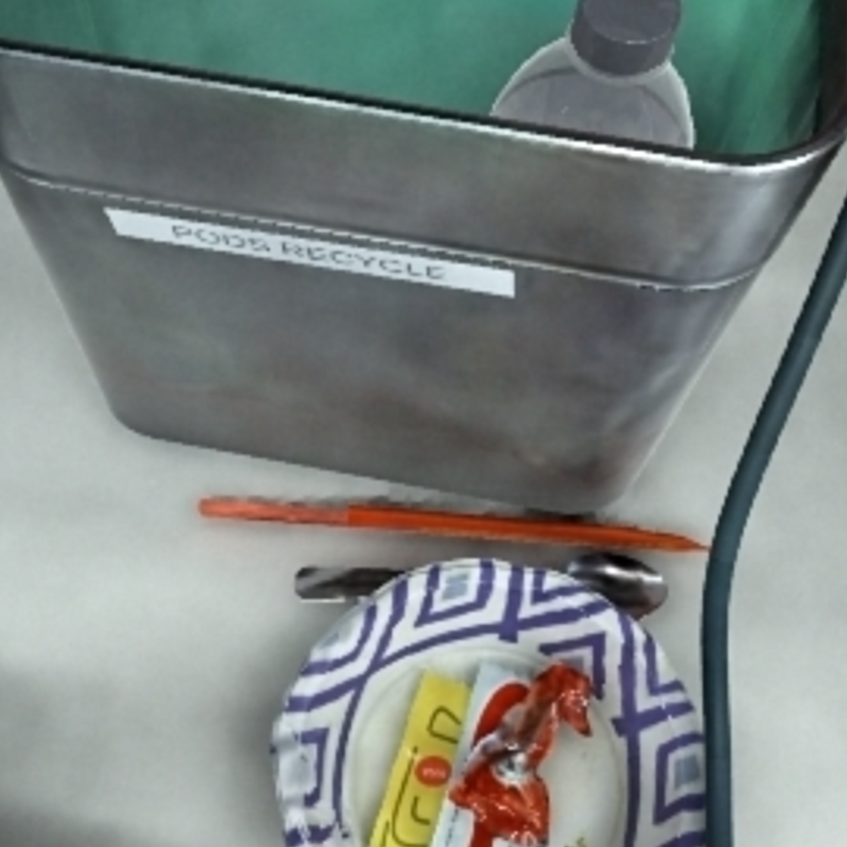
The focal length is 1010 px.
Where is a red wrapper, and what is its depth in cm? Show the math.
Location: (522, 729)
Endpoints: (492, 837), (558, 665)
Size in the image = √((558 - 492)² + (837 - 665)²) = 184 px
Real size ≈ 6.7 cm
Distance = focal length · real size / size in the image = 1010 · 6.7 / 184 = 36.8 cm
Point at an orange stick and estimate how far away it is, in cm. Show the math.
Location: (459, 528)
Endpoints: (198, 504), (699, 543)
Size in the image = √((699 - 198)² + (543 - 504)²) = 503 px
Real size ≈ 20.4 cm
Distance = focal length · real size / size in the image = 1010 · 20.4 / 503 = 41.0 cm
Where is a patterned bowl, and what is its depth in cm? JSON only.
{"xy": [327, 795], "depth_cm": 36.0}
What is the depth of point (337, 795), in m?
0.367
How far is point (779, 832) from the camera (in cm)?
37.3
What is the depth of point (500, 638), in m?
0.396
